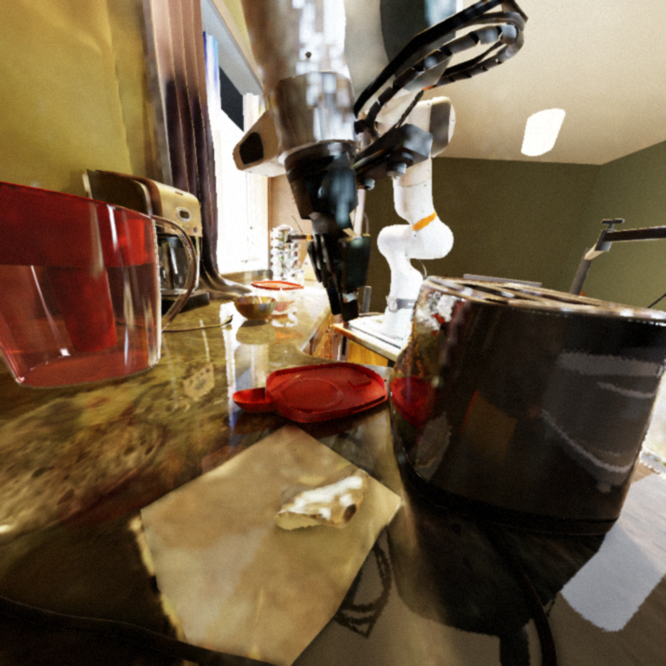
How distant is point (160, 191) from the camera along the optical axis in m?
0.63

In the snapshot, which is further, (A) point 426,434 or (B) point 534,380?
(A) point 426,434

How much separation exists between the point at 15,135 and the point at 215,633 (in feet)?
3.09

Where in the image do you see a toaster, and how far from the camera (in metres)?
(530, 425), 0.181 metres

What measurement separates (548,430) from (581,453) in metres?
0.03

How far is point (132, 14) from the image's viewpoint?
2.432 ft

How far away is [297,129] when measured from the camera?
0.712 feet

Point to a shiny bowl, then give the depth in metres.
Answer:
(249, 307), 0.665 metres

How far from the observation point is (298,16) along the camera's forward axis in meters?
0.19

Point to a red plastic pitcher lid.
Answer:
[294,396]

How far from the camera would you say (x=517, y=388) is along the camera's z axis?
0.18 m

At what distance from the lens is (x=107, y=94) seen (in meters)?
0.70

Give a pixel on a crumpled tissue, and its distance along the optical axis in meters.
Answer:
(329, 500), 0.186 meters

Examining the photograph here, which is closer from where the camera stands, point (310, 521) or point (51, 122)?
point (310, 521)

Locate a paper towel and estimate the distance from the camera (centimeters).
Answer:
[218, 531], 18.3 centimeters

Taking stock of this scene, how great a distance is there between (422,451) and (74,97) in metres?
1.10

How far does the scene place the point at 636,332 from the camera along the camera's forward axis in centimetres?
16.0

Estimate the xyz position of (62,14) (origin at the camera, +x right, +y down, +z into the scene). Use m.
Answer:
(-0.644, -0.757, 0.582)

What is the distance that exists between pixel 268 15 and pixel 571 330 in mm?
326

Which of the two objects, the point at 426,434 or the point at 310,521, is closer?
the point at 310,521

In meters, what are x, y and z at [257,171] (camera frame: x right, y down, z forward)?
(-0.086, -0.182, 0.276)

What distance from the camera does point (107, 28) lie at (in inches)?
26.72
